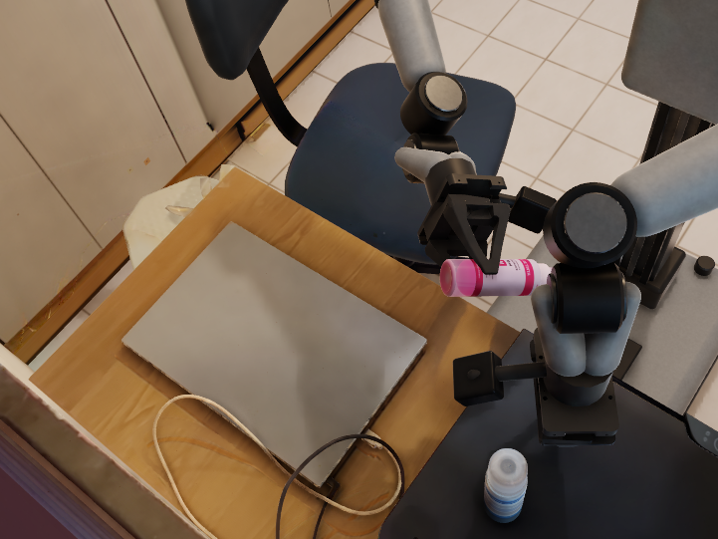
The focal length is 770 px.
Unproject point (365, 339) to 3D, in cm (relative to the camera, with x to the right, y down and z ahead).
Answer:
(1.0, 9.5, 106.0)

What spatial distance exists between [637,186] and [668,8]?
0.510 meters

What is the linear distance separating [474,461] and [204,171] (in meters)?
1.665

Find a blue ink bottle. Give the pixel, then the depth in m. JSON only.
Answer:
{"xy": [499, 504], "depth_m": 0.703}

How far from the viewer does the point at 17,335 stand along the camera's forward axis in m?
1.976

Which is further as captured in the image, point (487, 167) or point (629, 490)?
point (487, 167)

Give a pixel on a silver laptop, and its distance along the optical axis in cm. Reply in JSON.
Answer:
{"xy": [303, 367], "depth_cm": 105.0}

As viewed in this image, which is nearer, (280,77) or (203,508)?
(203,508)

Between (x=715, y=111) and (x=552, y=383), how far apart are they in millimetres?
586

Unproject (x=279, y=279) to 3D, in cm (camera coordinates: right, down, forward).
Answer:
(-11.6, 1.4, 112.5)

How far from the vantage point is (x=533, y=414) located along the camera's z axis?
0.816 metres

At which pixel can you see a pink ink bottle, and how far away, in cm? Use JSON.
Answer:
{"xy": [509, 281], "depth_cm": 76.5}

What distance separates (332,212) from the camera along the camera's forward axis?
1.569 m

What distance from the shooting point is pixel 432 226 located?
814 mm

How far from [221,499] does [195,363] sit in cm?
19.0

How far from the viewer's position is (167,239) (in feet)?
3.975

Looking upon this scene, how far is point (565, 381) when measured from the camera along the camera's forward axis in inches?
25.71

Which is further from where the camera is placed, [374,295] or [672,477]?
[374,295]

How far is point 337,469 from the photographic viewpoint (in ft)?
3.262

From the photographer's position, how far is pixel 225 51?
1358 mm
